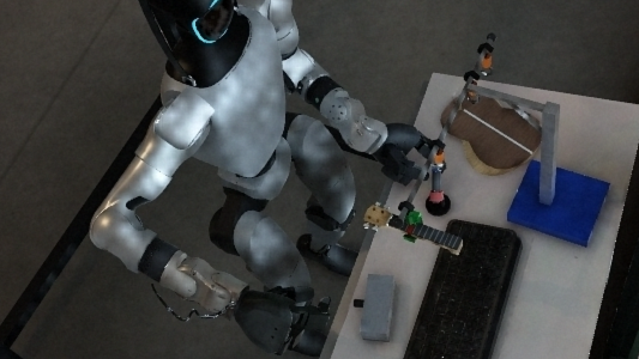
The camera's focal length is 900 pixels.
1. What's the distance from my viewpoint to the soundboard at [470, 154]?
5.4 feet
2. Of the point at [489, 79] and the point at [267, 174], which has the smaller depth?
the point at [267, 174]
3. What's the camera's distance to the point at [482, 84]?
5.7 feet
4. What depth would a depth sensor at the camera report for the point at [561, 220]?
5.0 feet
